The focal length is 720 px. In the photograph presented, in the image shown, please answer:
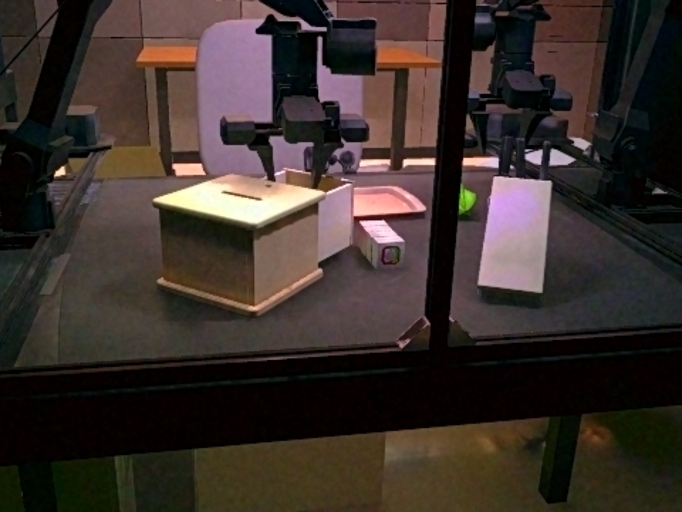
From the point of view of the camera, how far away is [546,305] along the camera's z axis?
863mm

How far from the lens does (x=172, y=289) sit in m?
0.854

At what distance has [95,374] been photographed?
2.145 ft

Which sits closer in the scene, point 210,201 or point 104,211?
point 210,201

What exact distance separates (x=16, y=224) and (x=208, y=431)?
459 mm

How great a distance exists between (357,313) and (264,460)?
0.830 m

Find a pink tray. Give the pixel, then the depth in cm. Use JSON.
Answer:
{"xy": [385, 205], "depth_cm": 121.3}

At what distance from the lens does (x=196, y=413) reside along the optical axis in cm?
71.3

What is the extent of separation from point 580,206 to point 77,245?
32.42 inches

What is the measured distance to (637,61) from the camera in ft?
3.704

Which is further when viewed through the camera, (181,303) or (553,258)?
(553,258)

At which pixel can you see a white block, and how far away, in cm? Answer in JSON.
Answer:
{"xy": [520, 251], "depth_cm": 85.8}

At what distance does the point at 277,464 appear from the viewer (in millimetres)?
1556

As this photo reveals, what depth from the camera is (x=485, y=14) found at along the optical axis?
1050 millimetres

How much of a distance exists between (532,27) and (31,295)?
778 mm

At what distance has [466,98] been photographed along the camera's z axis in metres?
0.629

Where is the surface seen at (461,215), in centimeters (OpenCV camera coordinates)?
(19.6, -6.6, 118.2)

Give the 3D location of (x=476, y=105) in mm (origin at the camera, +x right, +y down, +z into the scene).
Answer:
(203, -225, 1083)

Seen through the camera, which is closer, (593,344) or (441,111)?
(441,111)
